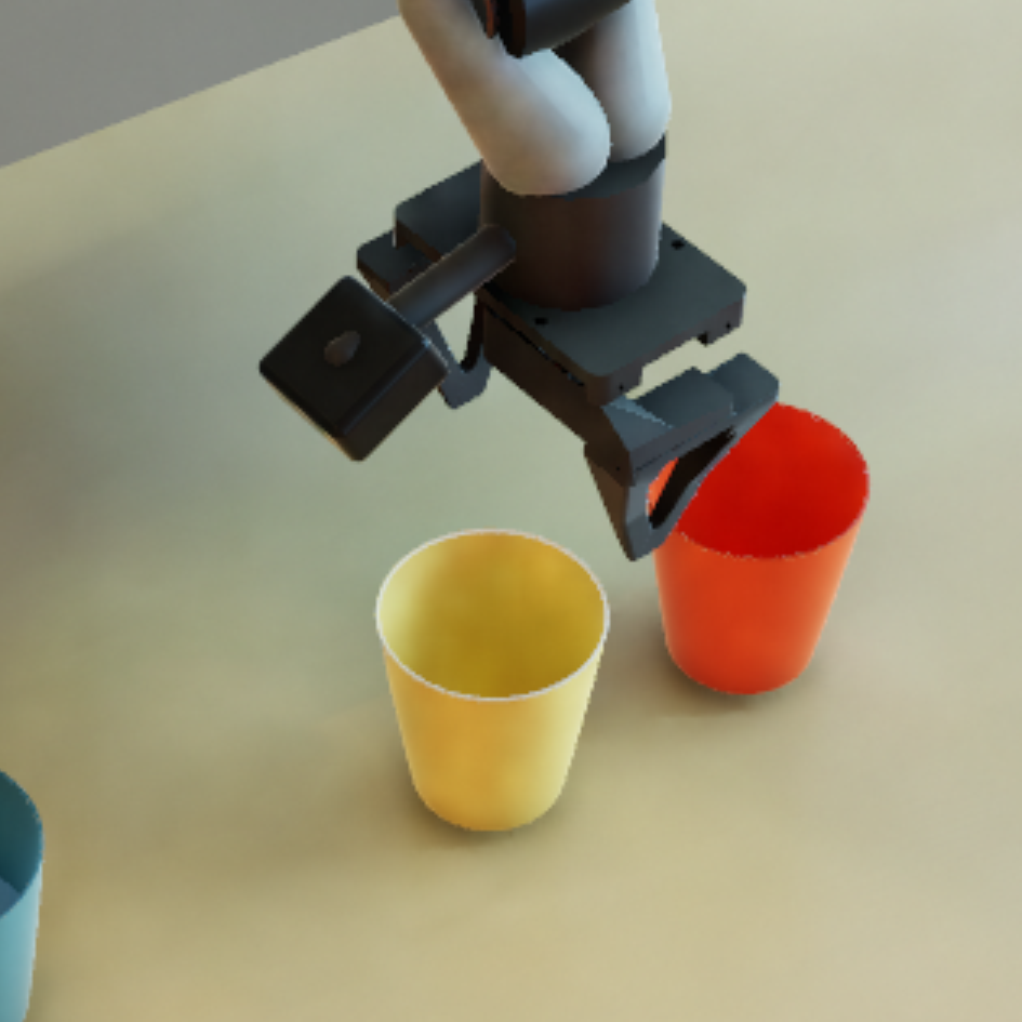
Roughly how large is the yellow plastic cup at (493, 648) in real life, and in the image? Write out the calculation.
Actual span ≈ 10.5 cm
Endpoints: (493, 528), (493, 830)
Span in the image = 830 - 528 = 302 px
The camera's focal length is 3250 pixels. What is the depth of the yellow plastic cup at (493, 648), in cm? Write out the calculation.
Depth = focal length · actual span / span in the image = 3250 · 10.5 / 302 = 113.0 cm
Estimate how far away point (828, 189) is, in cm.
136.1
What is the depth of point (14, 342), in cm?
132.0
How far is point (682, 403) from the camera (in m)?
1.012
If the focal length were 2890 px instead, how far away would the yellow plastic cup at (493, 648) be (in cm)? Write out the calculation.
Depth = focal length · actual span / span in the image = 2890 · 10.5 / 302 = 100.5 cm
